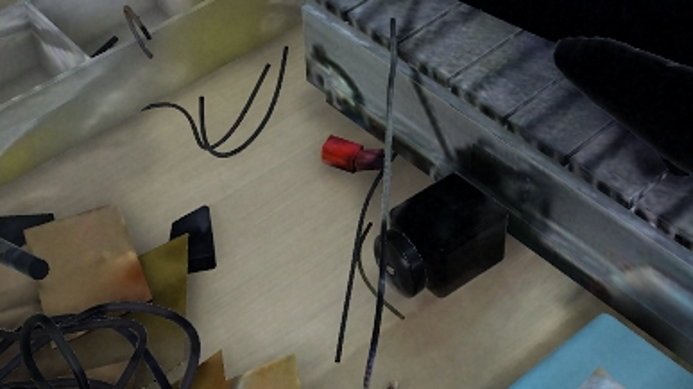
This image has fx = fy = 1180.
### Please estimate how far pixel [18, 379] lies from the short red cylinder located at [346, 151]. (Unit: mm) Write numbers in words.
two hundred ninety-six millimetres

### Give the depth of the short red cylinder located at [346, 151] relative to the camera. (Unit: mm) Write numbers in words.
eight hundred ninety-eight millimetres

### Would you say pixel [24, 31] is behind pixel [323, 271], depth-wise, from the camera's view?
yes

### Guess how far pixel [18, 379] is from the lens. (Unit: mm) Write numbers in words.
seven hundred sixty-one millimetres

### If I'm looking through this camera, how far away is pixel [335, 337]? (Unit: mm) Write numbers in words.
eight hundred two millimetres

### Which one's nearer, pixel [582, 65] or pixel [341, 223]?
pixel [582, 65]

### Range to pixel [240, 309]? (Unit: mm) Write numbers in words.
eight hundred twenty-one millimetres

